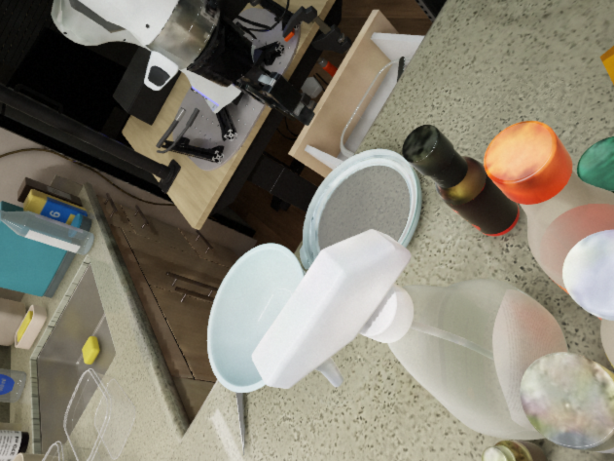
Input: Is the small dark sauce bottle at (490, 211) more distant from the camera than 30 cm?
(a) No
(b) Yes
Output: (b) Yes
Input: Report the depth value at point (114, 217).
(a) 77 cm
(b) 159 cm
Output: (b) 159 cm
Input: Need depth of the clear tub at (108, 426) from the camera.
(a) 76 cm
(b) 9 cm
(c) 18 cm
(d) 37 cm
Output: (a) 76 cm
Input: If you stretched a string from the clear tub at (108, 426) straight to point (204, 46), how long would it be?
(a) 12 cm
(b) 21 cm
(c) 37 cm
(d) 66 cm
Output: (d) 66 cm
